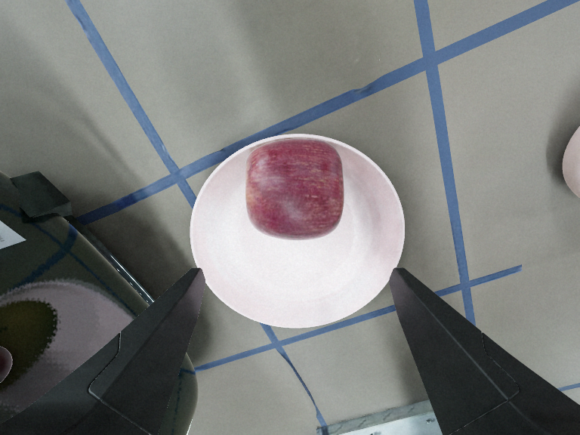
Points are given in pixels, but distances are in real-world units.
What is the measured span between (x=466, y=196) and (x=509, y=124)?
0.227ft

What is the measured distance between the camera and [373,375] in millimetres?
309

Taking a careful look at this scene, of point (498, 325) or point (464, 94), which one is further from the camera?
point (498, 325)

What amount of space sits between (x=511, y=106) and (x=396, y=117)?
99 millimetres

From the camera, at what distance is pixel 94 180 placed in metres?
0.212

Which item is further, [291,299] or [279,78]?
[291,299]

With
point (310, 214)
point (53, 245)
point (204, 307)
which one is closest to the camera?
point (310, 214)

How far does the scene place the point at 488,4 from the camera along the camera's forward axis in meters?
0.167

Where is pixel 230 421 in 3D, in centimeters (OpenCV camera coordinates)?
(-9.3, 31.8, 34.3)

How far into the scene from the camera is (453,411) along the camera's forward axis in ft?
0.223

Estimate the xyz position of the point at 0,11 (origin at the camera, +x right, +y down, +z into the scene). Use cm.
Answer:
(-22.1, -15.7, 16.7)

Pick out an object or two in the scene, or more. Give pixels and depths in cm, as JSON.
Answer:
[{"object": "dark red apple", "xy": [307, 180], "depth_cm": 13.1}]

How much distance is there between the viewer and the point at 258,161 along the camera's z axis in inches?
5.52

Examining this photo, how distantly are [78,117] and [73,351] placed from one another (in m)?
0.187

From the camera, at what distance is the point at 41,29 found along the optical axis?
17.1 cm

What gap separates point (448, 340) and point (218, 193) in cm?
18.5

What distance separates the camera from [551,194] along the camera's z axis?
219mm

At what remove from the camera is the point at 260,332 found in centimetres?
28.0
